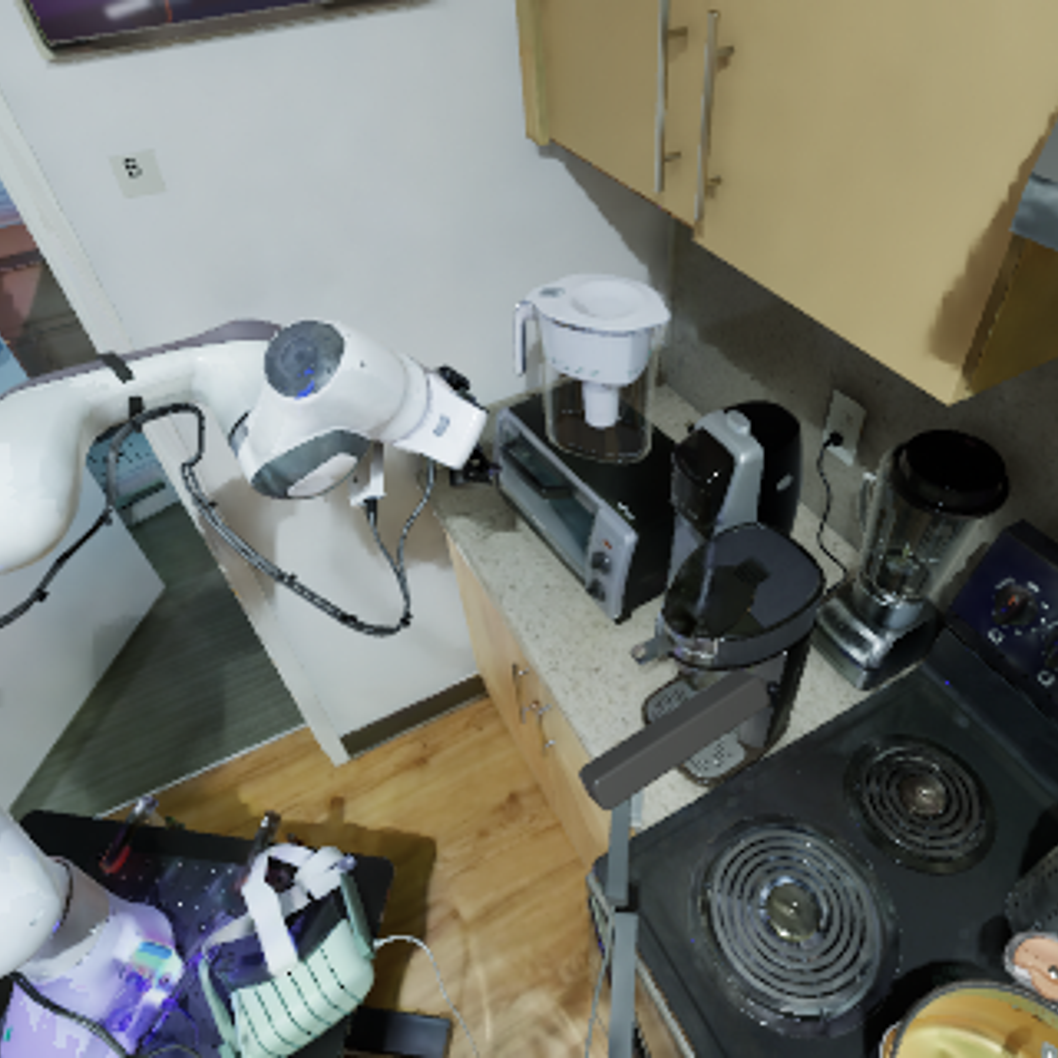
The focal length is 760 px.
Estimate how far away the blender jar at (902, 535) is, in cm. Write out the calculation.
True span ≈ 15.8 cm
Edge pixels: (860, 494), (945, 576)
Span in the image = sqrt((945 - 860)^2 + (576 - 494)^2) = 118 px
Distance from the camera = focal length * true span / span in the image = 760 * 15.8 / 118 = 101.8 cm
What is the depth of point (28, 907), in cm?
68.8
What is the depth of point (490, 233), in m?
1.311
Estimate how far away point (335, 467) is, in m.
0.690
